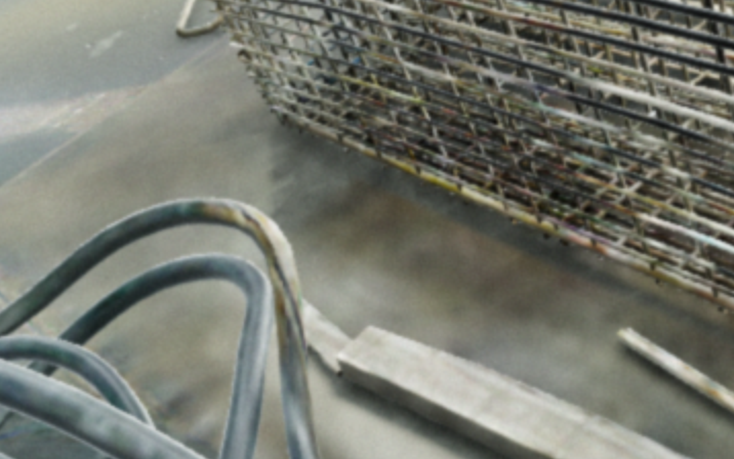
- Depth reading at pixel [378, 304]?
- ~43.1 centimeters.
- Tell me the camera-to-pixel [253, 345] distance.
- ~31.4 centimeters.
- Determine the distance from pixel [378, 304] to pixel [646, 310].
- ~9.2 centimeters.
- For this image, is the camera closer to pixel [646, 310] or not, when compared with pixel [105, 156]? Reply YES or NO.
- YES.
